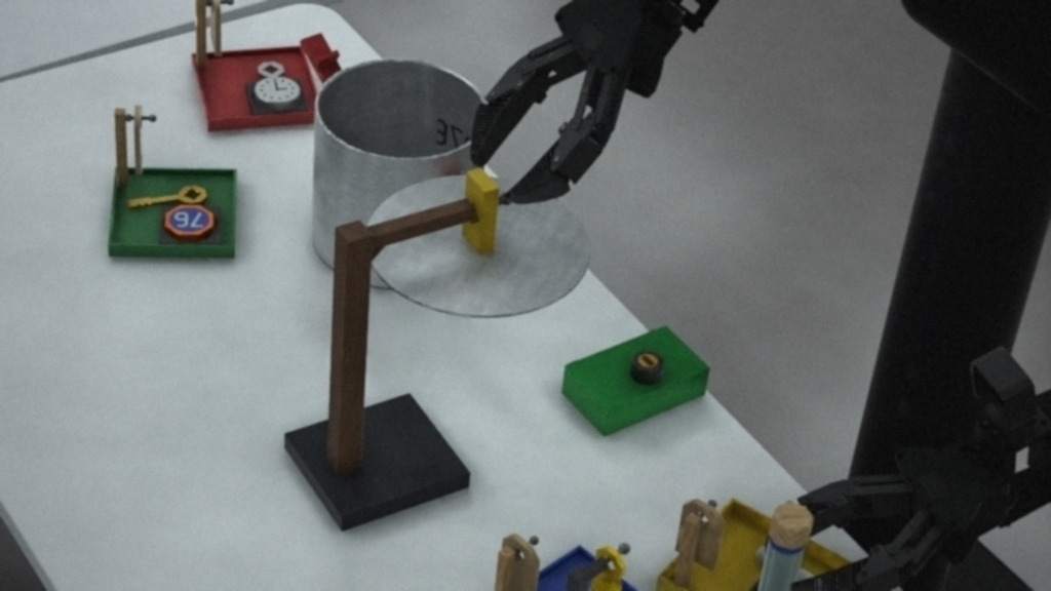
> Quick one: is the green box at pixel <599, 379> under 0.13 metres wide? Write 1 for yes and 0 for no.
1
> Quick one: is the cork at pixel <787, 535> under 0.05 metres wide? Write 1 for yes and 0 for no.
1
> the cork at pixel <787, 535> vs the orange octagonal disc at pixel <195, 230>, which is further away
the orange octagonal disc
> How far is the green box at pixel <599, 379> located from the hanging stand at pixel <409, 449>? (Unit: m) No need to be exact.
0.2 metres
